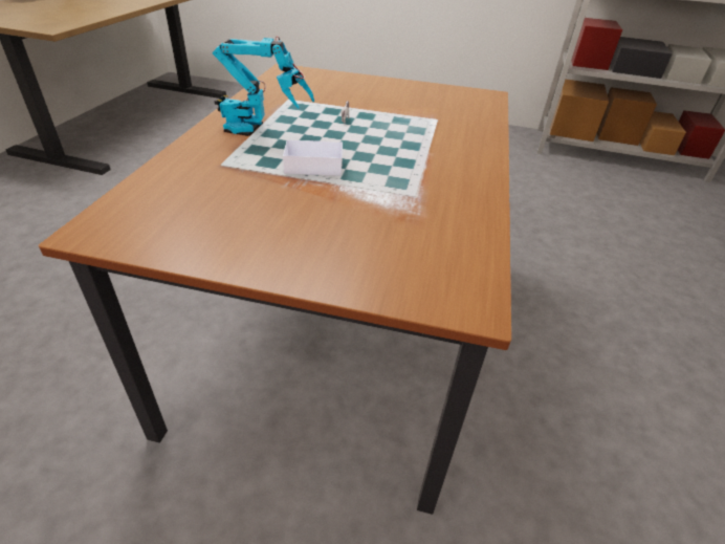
d(the white box at x=307, y=159, the surface at x=456, y=218): 0.40 m.
camera range to the surface at x=579, y=233: 2.41 m.
distance the surface at x=439, y=306 to the surface at x=293, y=169: 0.56 m.
depth of the white box at x=307, y=159: 1.18 m.
the surface at x=321, y=294 z-depth: 0.86 m.
